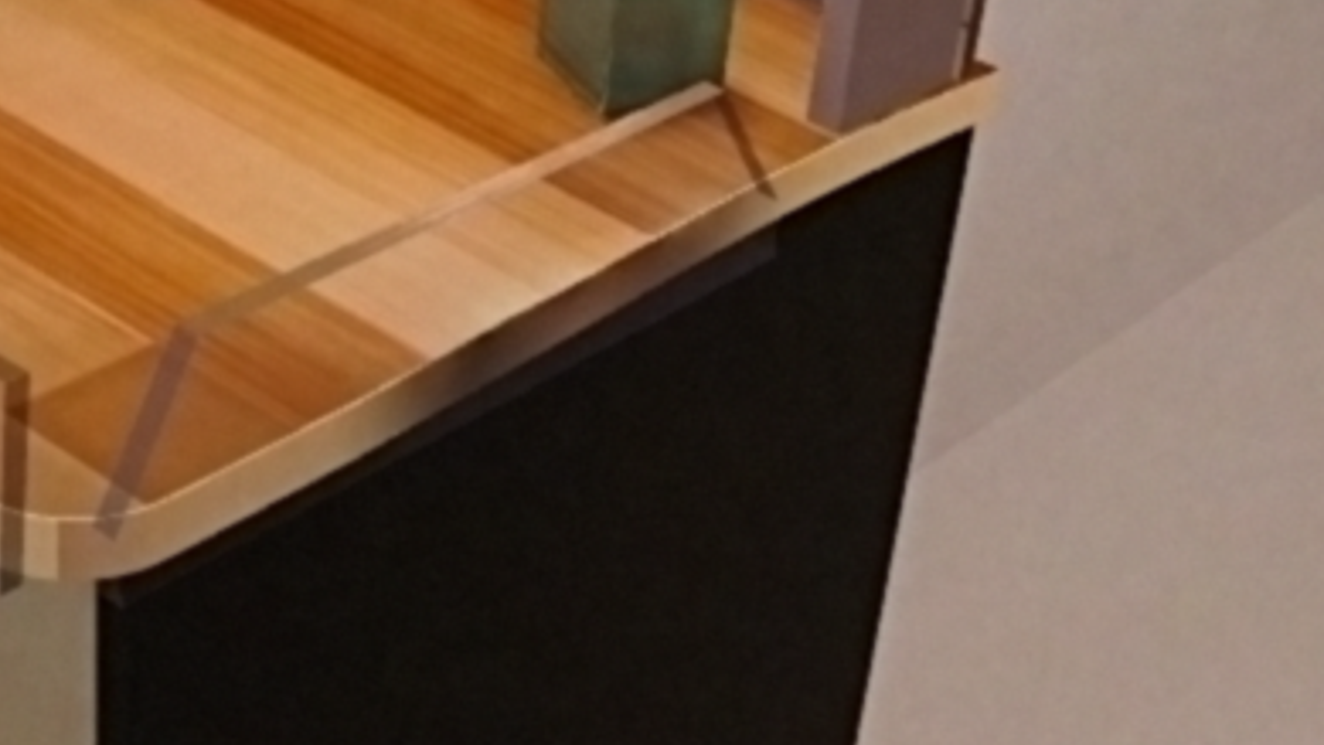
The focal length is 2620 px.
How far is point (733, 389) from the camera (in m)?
0.54
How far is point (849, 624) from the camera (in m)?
0.64
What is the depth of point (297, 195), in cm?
48.6
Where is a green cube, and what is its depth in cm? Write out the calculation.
Location: (648, 15)
Edge pixels: (538, 15), (730, 15)
Size in pixels = 730 - 538 = 192 px
Real size ≈ 4.1 cm
Depth = focal length · real size / size in pixels = 2620 · 4.1 / 192 = 55.9 cm
